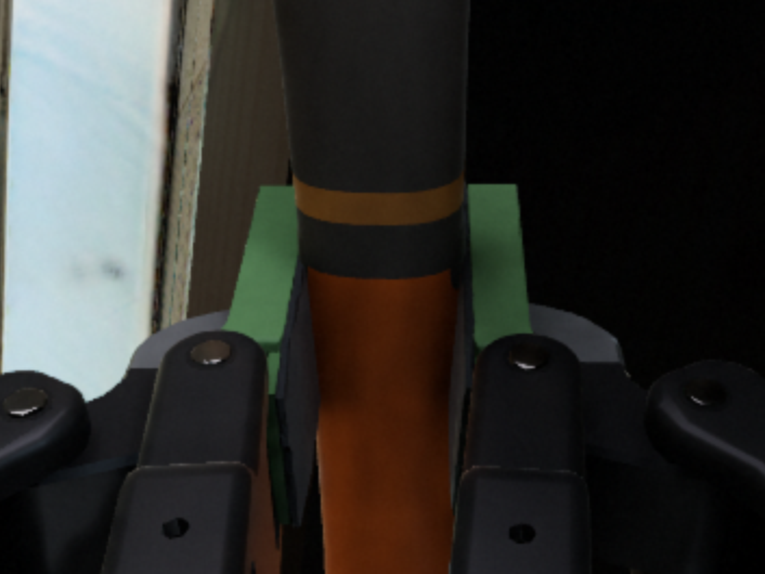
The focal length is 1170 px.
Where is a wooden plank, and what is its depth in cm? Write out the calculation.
Pixel: (74, 161)
Edges: (8, 53), (177, 56)
Apparent size = √((177 − 8)² + (56 − 53)²) = 169 px
True size ≈ 8.9 cm
Distance from the camera = focal length × true size ÷ apparent size = 1170 × 8.9 ÷ 169 = 61.6 cm
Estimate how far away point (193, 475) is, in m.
0.106
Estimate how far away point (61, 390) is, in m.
0.124
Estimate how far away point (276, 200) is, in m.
0.163
